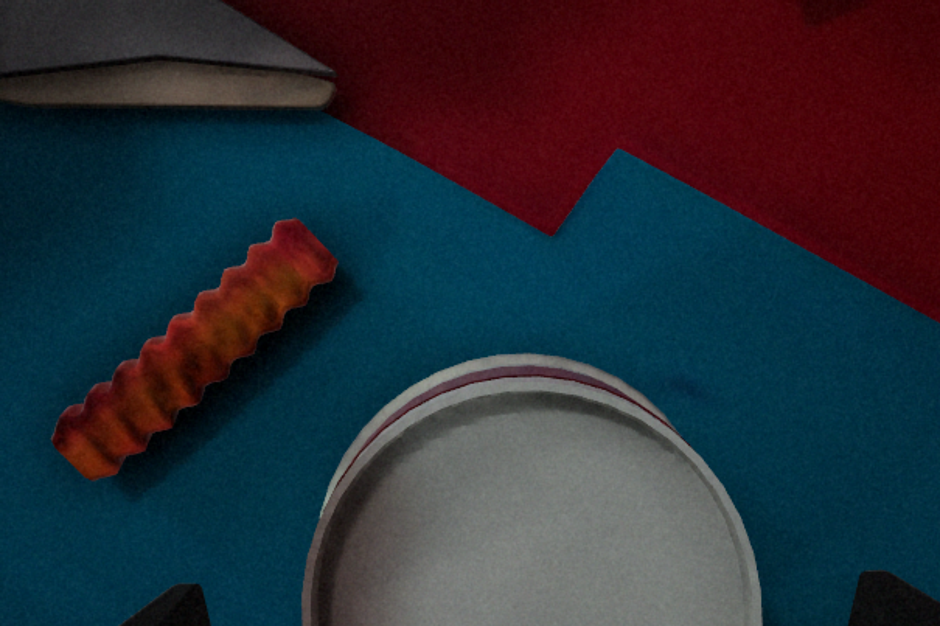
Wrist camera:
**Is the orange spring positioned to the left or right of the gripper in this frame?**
left

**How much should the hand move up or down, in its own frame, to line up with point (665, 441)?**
up by 0.019 m

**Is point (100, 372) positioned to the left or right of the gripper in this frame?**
left

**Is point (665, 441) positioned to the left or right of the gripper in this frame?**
right

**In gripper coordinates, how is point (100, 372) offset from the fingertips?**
left by 0.082 m, down by 0.011 m and forward by 0.079 m

